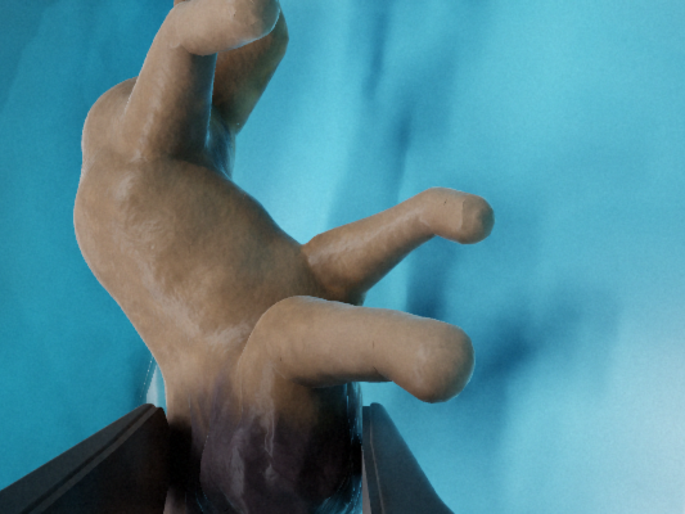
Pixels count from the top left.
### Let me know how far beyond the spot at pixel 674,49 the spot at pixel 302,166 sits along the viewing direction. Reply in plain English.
About 5.6 cm further away.

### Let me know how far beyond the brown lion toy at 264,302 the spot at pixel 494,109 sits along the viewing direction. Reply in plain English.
About 3.0 cm further away.

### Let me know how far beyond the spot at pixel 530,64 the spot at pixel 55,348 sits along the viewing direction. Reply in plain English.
About 6.3 cm further away.

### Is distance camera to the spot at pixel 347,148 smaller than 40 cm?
Yep.

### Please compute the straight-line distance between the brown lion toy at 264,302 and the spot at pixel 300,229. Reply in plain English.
My estimate is 6.7 cm.

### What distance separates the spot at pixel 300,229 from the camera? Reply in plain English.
Maybe 17.4 cm.

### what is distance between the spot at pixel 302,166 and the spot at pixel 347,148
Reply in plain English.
I get 1.4 cm.

